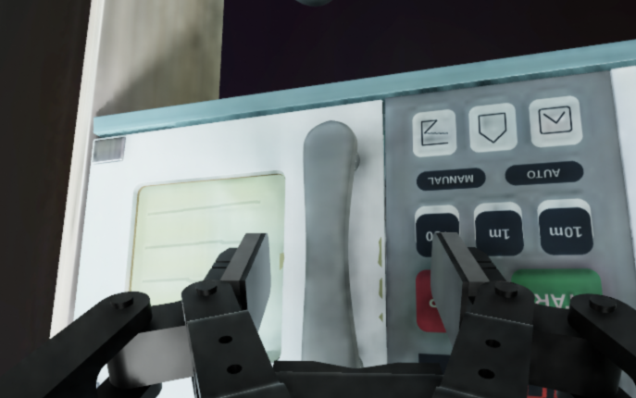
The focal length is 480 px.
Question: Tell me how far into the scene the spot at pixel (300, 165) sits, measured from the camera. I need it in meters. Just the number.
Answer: 0.202

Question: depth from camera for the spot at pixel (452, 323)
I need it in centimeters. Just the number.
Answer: 13.1

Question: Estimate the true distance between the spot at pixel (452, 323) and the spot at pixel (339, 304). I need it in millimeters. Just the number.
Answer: 38

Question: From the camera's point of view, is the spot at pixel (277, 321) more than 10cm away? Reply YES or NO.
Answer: YES

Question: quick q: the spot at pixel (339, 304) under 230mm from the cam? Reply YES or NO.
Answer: YES

